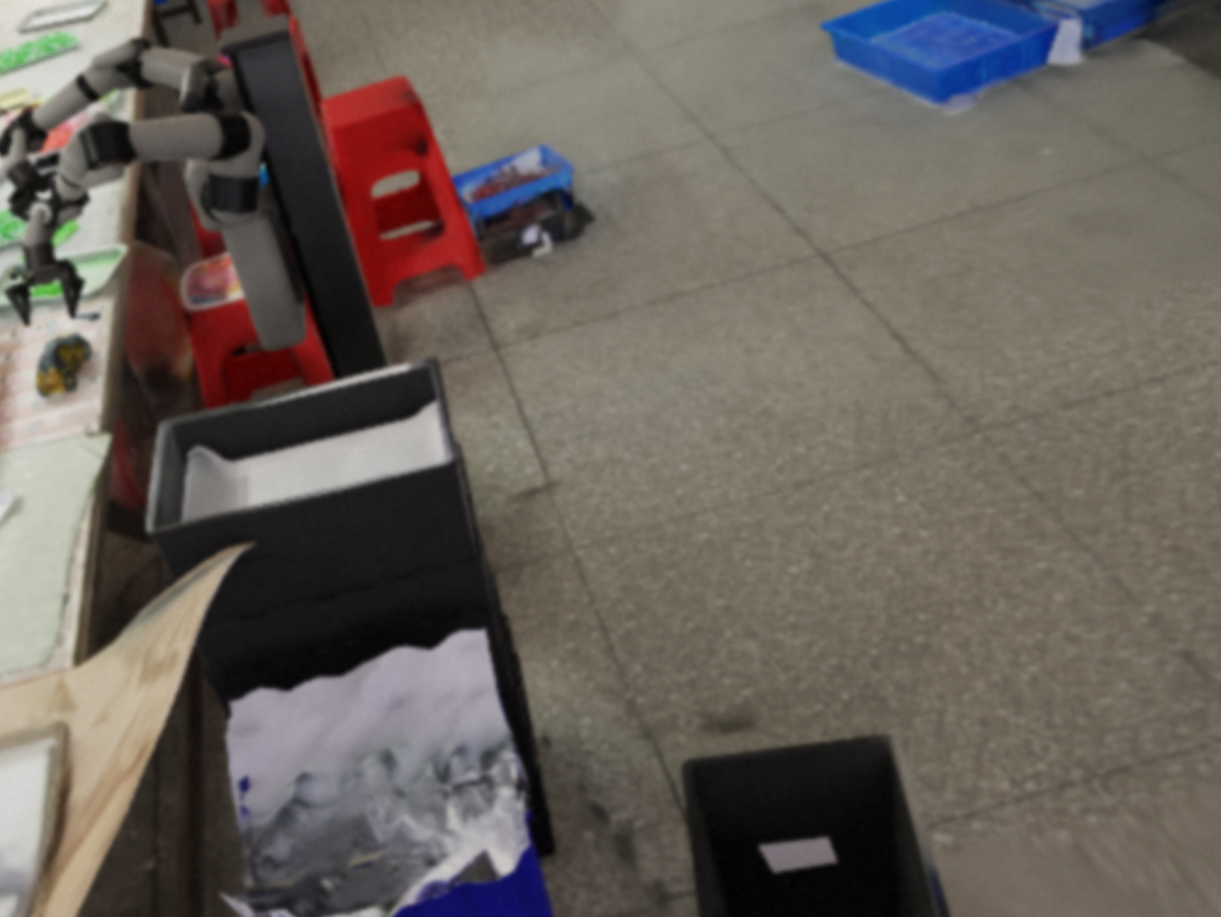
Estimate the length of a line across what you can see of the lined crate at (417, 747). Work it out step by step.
Actual size ≈ 41.1 cm
Edges: (231, 777), (527, 777)
Size in pixels = 527 - 231 = 296 px
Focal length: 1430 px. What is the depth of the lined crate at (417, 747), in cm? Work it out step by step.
Depth = focal length * actual size / size in pixels = 1430 * 41.1 / 296 = 198.6 cm
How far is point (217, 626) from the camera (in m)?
2.114
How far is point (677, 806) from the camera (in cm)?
245.3
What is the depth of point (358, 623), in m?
2.138
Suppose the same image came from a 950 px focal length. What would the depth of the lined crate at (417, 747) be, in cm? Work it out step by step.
Depth = focal length * actual size / size in pixels = 950 * 41.1 / 296 = 131.9 cm
